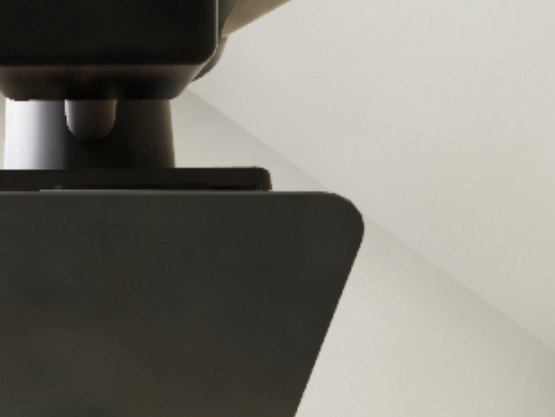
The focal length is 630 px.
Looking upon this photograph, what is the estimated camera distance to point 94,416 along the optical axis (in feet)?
0.350

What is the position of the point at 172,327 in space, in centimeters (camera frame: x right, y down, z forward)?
(-1.7, 1.9, 9.6)

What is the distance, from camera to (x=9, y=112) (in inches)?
7.60

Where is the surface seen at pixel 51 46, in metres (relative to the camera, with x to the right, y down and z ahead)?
(-0.037, -0.027, 0.099)

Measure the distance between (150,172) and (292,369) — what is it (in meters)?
0.081

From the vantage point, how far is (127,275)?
0.287ft

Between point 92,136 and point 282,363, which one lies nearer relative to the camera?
point 282,363

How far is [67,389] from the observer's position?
3.95 inches

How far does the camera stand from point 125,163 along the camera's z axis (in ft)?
0.581

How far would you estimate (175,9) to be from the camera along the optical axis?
0.343 ft

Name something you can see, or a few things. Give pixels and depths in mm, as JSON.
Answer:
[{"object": "dark grey phone back cover", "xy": [98, 334], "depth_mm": 94}]

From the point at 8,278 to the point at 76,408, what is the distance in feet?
0.111

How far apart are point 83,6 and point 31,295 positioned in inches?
1.89

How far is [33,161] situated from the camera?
17.4 cm

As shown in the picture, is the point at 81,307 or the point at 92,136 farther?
the point at 92,136

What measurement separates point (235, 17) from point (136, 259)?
0.174 metres

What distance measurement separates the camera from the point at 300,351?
107 millimetres
